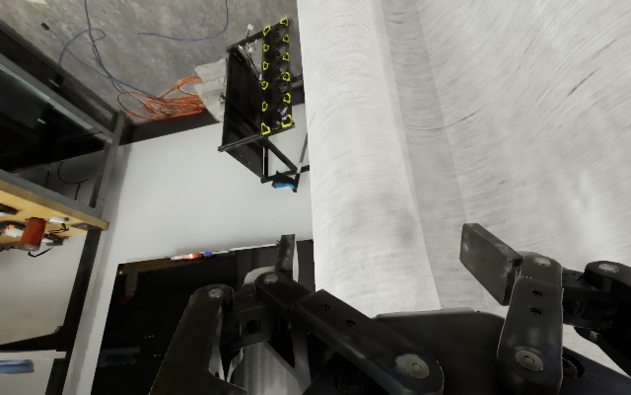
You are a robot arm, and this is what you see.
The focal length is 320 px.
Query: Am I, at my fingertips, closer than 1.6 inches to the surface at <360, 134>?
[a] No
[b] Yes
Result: a
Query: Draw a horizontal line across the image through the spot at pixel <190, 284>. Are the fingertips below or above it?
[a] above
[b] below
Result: a
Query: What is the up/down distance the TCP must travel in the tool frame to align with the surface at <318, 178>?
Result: 0.8 inches up
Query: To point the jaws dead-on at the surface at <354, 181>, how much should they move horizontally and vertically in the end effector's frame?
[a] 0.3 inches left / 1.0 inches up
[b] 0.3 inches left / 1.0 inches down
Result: a
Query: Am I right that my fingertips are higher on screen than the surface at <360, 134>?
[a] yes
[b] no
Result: b
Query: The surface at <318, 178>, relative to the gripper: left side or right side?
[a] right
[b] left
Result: b
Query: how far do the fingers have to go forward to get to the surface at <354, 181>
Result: 1.0 inches
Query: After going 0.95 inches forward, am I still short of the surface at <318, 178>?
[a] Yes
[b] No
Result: a
